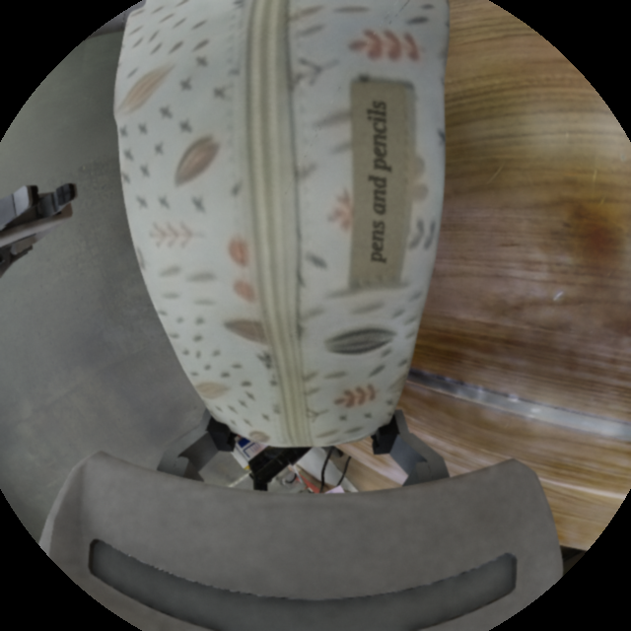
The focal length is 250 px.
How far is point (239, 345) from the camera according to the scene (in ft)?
0.25

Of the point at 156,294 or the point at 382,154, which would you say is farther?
the point at 156,294

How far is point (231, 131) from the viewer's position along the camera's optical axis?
40 mm

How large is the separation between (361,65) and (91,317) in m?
0.94

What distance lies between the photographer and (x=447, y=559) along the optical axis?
41 millimetres

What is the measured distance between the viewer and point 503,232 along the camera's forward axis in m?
0.12

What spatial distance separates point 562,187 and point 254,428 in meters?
0.21

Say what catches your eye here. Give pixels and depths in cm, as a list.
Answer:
- white pouch (271, 291): 6.2 cm

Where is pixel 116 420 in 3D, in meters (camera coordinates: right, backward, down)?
(-0.750, -0.665, 0.397)

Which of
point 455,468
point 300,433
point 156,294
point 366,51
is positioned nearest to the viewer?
point 366,51

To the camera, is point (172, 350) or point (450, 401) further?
point (172, 350)

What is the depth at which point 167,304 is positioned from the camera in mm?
68

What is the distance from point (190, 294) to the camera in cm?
6.4

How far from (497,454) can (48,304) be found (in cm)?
111.0

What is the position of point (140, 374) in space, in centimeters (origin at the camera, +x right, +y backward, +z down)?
(-63.6, -72.9, 21.3)

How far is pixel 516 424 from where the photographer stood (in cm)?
16.0

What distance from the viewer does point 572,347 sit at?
0.348 ft

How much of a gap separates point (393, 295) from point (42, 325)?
1.00 meters
